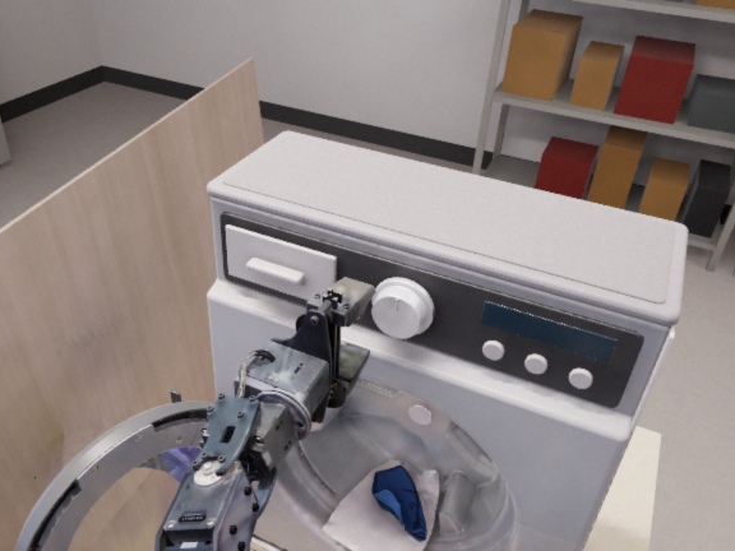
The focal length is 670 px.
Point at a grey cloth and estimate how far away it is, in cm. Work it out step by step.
Location: (368, 532)
Edges: (338, 505), (436, 505)
Size in pixels = 436 - 338 = 98 px
Physical size: about 10.6 cm
Depth = focal length * physical size / size in pixels = 670 * 10.6 / 98 = 72.5 cm
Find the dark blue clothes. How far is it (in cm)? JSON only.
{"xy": [398, 495], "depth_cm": 74.1}
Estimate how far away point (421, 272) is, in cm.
49.5
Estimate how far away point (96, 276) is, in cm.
115.6
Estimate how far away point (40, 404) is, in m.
1.060
